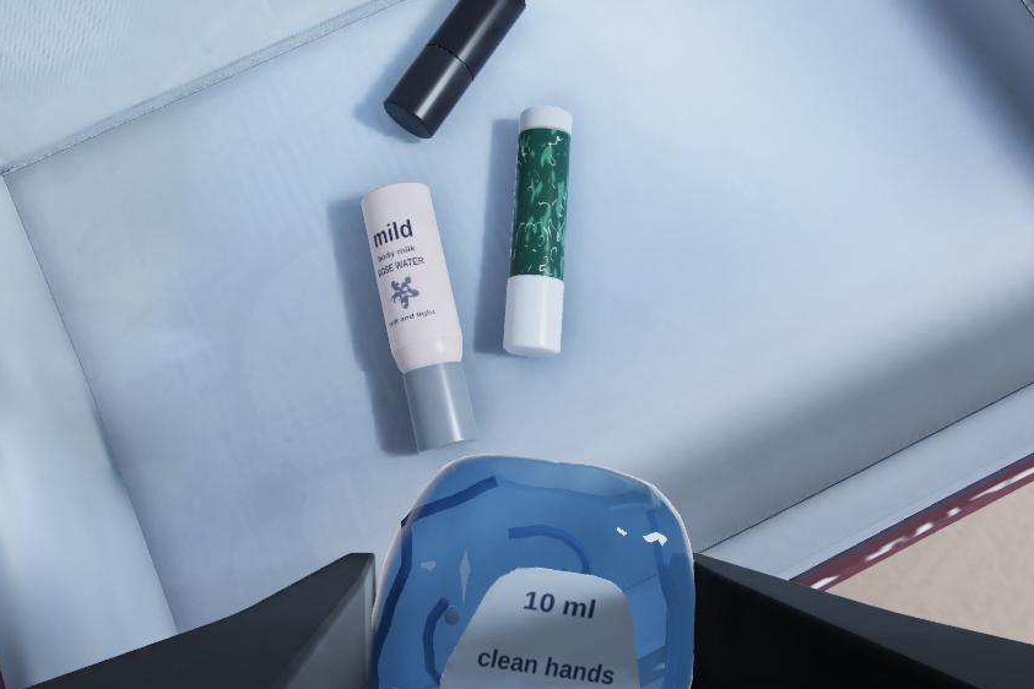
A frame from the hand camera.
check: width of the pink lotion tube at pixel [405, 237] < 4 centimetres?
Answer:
Yep
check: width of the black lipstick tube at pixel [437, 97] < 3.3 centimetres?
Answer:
Yep
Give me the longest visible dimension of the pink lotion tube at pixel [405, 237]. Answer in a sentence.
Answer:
Judging from the image, the pink lotion tube at pixel [405, 237] is about 5.1 centimetres long.
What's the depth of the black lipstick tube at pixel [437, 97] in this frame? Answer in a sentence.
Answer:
From the viewpoint of this photo, the black lipstick tube at pixel [437, 97] is 27.8 centimetres away.
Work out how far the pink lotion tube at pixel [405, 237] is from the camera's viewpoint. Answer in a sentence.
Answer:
The camera's distance to the pink lotion tube at pixel [405, 237] comes out to 26.3 centimetres.
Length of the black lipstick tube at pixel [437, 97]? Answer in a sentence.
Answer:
The true length of the black lipstick tube at pixel [437, 97], not its pixel size, is 2.7 centimetres.
